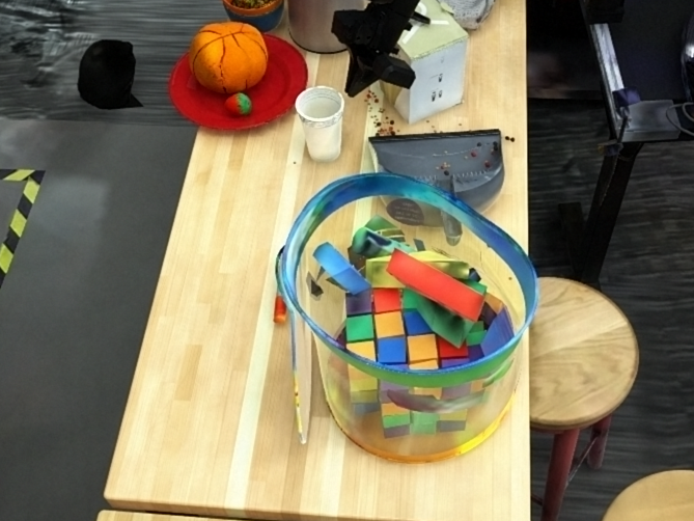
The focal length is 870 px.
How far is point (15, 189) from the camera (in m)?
2.861
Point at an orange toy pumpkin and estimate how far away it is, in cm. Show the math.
Position in the image: (232, 60)
Edges: (188, 57), (267, 57)
Apparent size = 267 - 188 = 79 px
Physical size ≈ 14.1 cm
Distance from the camera = focal length · physical size / apparent size = 870 · 14.1 / 79 = 155.3 cm
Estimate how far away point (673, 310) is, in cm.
245.6
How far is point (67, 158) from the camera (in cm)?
292.2
